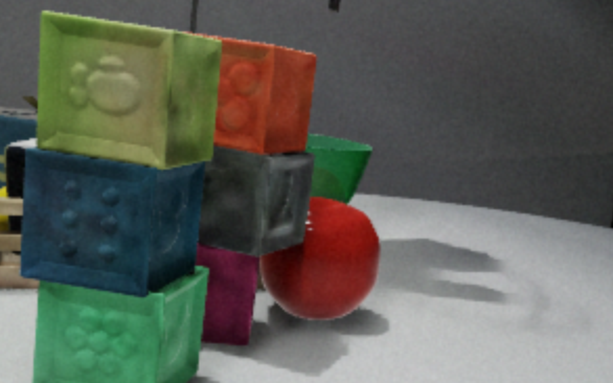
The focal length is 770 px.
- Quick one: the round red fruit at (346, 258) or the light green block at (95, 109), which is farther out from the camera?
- The round red fruit.
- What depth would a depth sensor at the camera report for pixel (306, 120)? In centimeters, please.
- Roughly 44.2 cm.
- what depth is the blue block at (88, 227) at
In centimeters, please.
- Roughly 32.9 cm.
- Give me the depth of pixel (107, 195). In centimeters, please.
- Roughly 32.2 cm.
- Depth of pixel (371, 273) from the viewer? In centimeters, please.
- Roughly 47.7 cm.
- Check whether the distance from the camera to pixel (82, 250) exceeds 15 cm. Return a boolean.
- True
